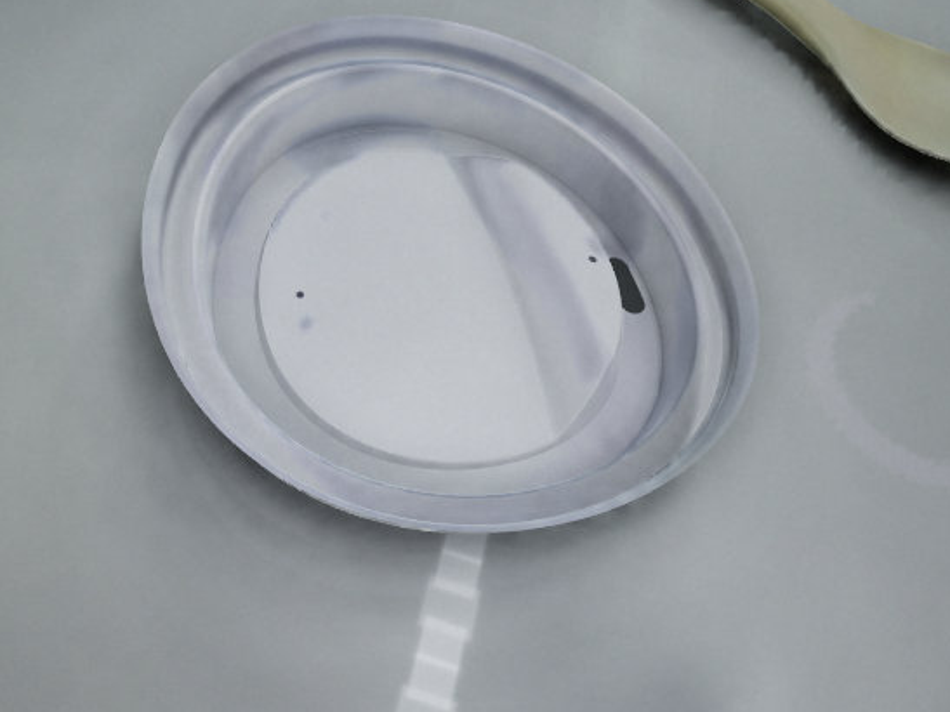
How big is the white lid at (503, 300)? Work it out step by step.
Real size ≈ 9.7 cm
Edges: (149, 182), (750, 382)
Size in the image = √((750 − 149)² + (382 − 182)²) = 633 px
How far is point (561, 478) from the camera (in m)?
0.135
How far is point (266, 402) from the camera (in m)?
0.137
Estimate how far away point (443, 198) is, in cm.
16.0
